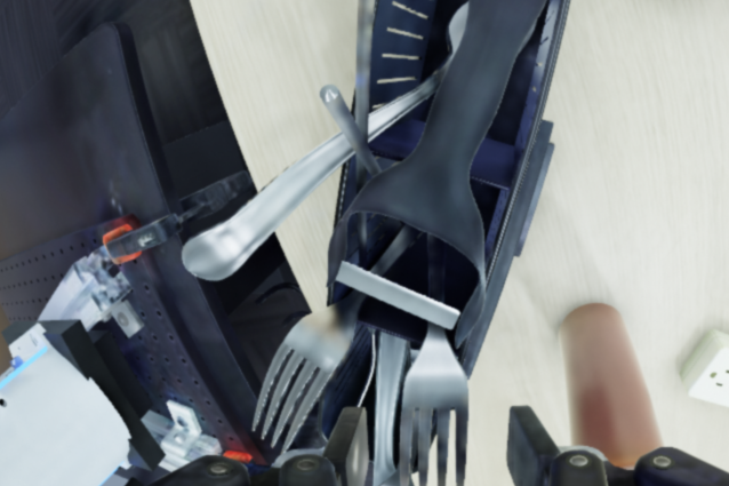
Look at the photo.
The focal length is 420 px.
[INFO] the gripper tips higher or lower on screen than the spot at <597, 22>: lower
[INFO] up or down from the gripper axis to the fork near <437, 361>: up
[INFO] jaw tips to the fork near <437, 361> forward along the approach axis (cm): 3.5
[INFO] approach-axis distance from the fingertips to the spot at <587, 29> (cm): 7.8
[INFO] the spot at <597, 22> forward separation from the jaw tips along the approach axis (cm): 7.5
